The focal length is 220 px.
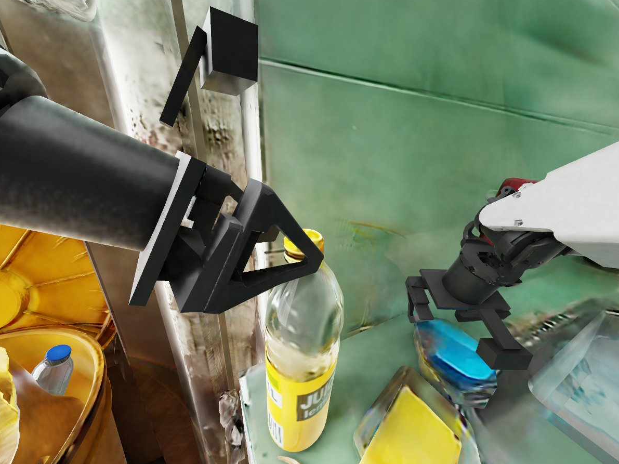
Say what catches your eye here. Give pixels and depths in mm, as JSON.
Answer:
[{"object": "plastic bottle", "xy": [306, 368], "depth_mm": 197}]

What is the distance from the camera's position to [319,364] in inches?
7.93

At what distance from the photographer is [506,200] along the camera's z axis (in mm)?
226

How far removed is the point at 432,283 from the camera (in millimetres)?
332

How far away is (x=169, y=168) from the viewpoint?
0.346 feet

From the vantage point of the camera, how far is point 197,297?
0.10 m

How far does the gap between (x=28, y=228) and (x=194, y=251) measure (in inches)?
2.48

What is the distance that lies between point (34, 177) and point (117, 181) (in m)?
0.02

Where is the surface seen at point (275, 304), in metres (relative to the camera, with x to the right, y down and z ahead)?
(-0.032, 0.064, 0.192)

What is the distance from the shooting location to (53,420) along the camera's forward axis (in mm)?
314

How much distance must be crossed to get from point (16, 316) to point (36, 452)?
0.986 ft

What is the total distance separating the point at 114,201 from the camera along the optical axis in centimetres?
9.0

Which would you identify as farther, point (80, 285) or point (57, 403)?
point (80, 285)

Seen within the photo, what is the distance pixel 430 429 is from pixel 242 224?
32.0 cm

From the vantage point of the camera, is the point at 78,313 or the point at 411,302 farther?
the point at 78,313

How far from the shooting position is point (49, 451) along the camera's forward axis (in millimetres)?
280

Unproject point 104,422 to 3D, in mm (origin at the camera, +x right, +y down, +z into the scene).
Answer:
(-312, 287, 326)

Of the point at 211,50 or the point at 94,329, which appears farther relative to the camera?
the point at 94,329
